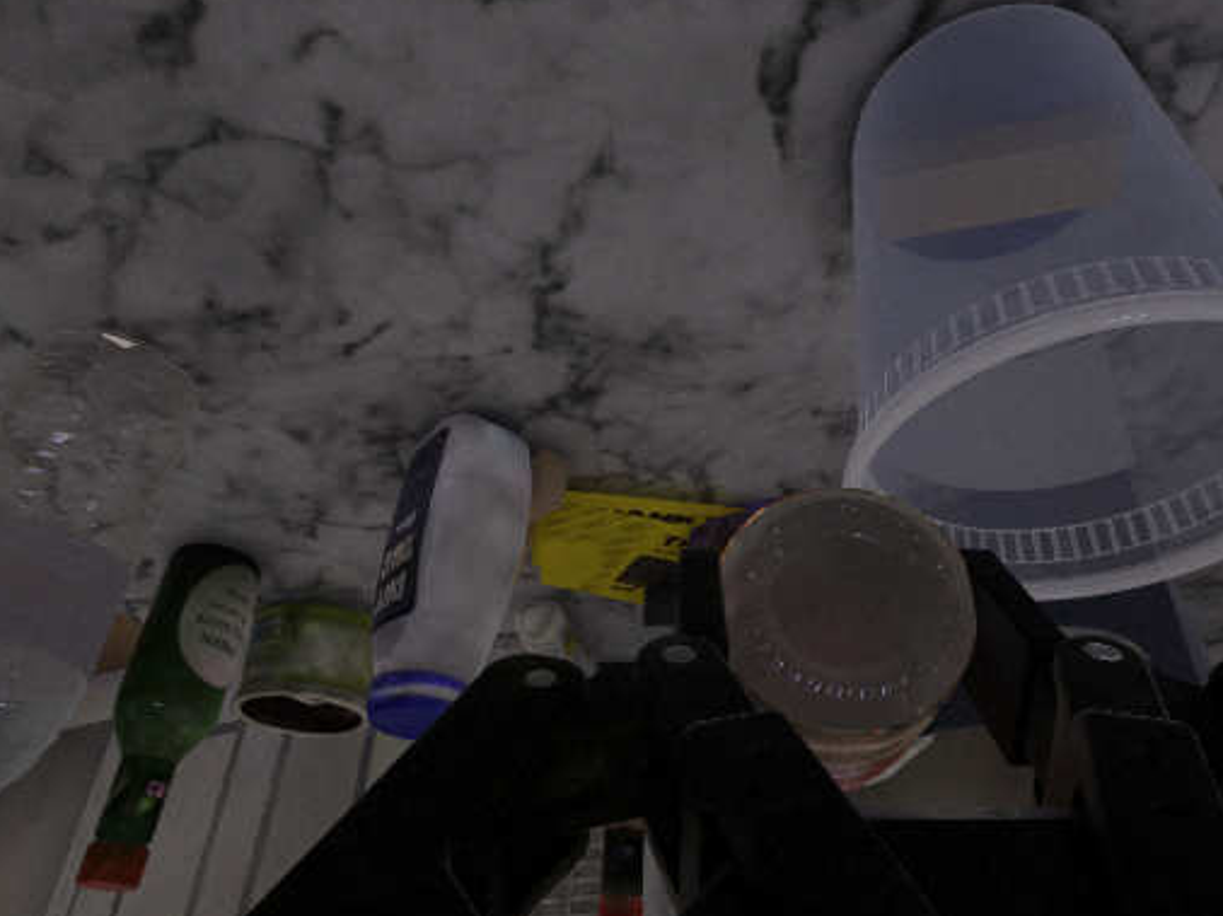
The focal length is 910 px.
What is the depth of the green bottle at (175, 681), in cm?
44.9
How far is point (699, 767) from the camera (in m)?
0.10
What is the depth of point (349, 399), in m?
0.41
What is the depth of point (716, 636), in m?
0.13
